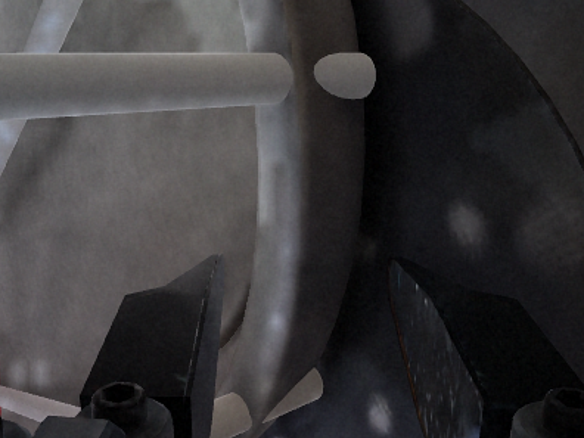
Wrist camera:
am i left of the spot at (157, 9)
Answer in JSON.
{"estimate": false}

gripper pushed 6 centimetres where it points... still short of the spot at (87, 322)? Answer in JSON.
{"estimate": true}

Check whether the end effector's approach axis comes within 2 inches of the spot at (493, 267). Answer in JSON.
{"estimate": true}

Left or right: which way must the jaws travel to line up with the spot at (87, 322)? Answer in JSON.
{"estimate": "left"}

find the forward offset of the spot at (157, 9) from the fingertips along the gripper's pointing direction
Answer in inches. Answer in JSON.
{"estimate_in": 3.9}

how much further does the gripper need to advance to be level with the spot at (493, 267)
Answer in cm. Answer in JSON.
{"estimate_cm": 1.0}

